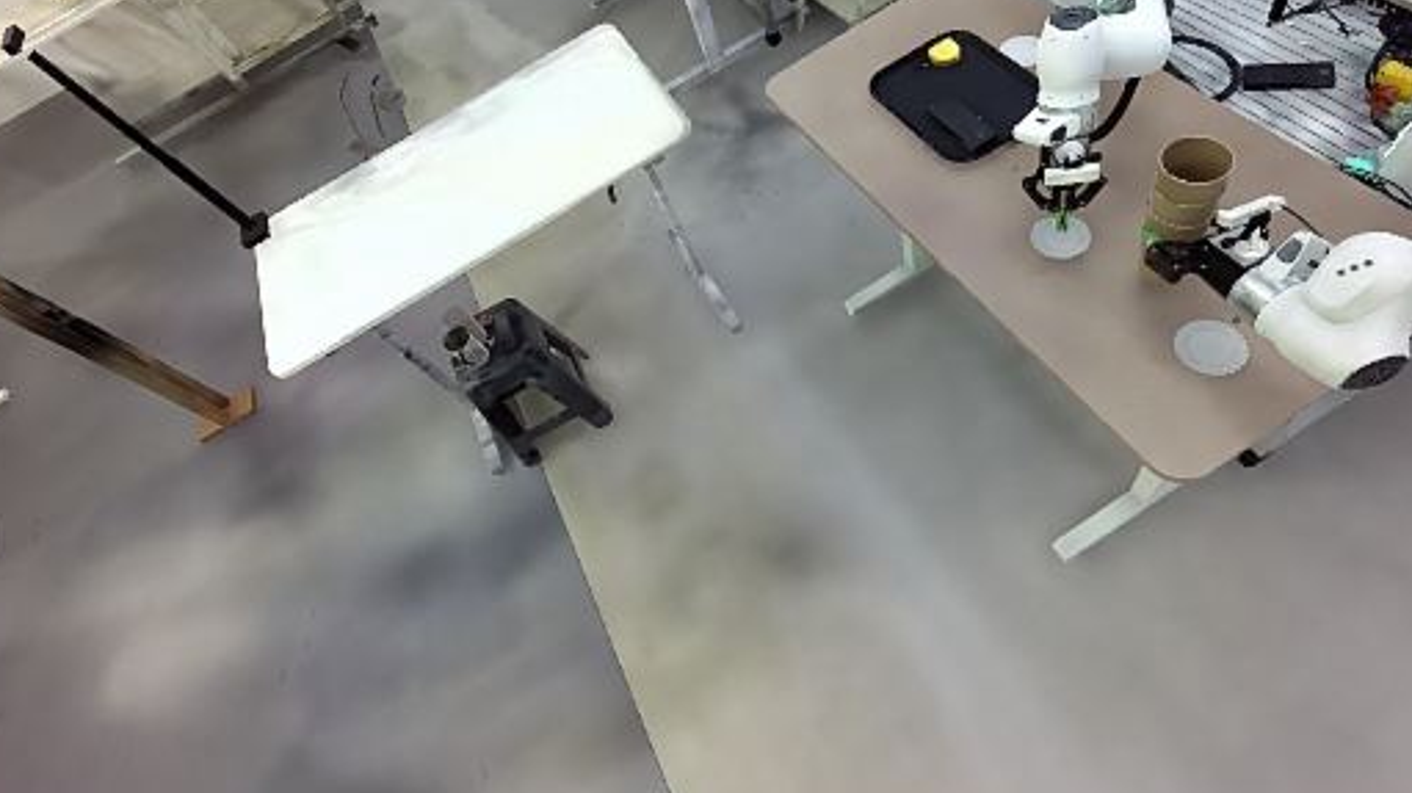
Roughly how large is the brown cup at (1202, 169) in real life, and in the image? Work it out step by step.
Real size ≈ 10.2 cm
Opposite edges: (1158, 169), (1231, 169)
Size in the image = 1231 − 1158 = 73 px
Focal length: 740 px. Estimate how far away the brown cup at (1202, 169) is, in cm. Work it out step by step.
Distance = focal length × real size ÷ size in the image = 740 × 10.2 ÷ 73 = 103.4 cm
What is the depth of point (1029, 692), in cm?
171.8
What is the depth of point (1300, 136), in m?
1.45
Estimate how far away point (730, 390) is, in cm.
236.7
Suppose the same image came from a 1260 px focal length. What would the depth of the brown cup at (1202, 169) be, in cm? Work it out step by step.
Distance = focal length × real size ÷ size in the image = 1260 × 10.2 ÷ 73 = 176.1 cm
